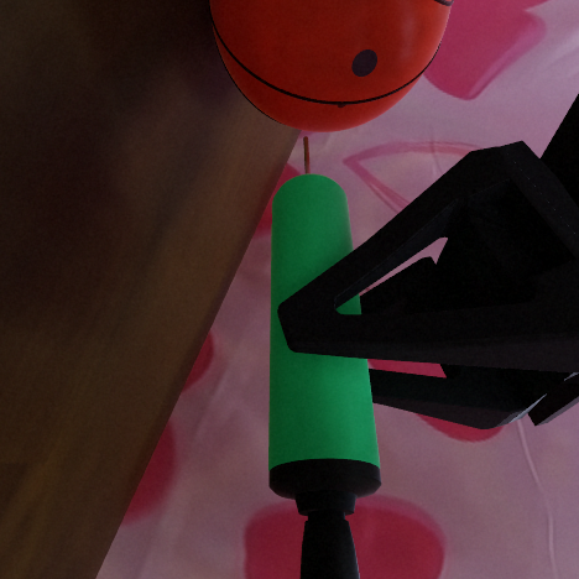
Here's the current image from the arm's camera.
Q: Which one's further back, the green hand pump seen at <329, 475> or pixel <312, 55>?
A: pixel <312, 55>
Q: distance camera the orange basketball seen at <321, 58>
Answer in millimetres. Just the number.
A: 218
Q: which one is more distant pixel <10, 334> or pixel <123, 37>
A: pixel <123, 37>
Q: Could you check if pixel <239, 64> is closer to the camera than 600mm? Answer yes or no.
A: yes
Q: Report the point-to-point distance between pixel <239, 64> and the orange basketball seen at <321, 58>. Answer in millimetres. Just the number.
A: 46
Q: Length of the straight line joining pixel <312, 55> and the green hand pump seen at <329, 475> in millimetres? Just the number.
A: 189
Q: Tell me how far it is between pixel <296, 12> and pixel <41, 178>. Answer in millimetres. Just the number.
A: 130
Q: depth check: pixel <296, 12> vs pixel <41, 178>, which is farther
A: pixel <296, 12>
